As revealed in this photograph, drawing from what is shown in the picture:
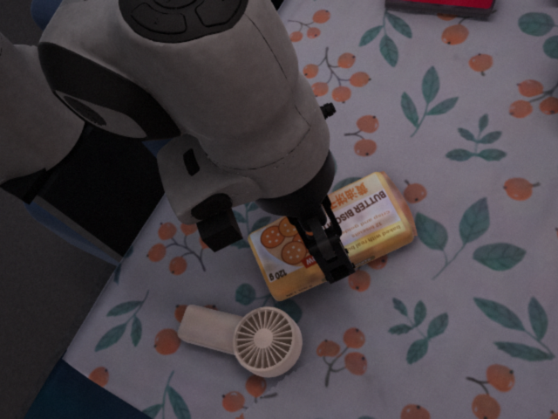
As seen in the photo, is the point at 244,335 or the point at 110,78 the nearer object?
the point at 110,78

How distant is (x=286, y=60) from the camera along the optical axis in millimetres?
405

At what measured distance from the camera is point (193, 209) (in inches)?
19.17

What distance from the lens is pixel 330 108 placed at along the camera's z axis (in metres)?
0.496

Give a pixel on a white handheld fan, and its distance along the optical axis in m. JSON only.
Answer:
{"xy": [281, 339], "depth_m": 0.618}

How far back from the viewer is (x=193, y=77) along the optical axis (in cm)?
37.3

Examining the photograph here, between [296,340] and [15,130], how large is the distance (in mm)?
411

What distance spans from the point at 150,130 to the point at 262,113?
0.258 ft

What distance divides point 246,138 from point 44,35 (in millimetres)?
146

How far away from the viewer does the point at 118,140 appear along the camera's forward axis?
89.1cm

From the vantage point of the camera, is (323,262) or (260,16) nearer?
(260,16)

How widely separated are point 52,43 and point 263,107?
14.1 centimetres

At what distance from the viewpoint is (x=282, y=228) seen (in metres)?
0.672

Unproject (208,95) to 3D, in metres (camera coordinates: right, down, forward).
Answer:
(-0.040, -0.065, 0.385)

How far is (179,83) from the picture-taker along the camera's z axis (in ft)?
1.245

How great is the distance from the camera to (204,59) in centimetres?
36.4

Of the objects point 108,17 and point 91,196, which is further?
point 91,196

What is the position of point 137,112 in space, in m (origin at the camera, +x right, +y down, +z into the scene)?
(-0.088, -0.060, 0.420)
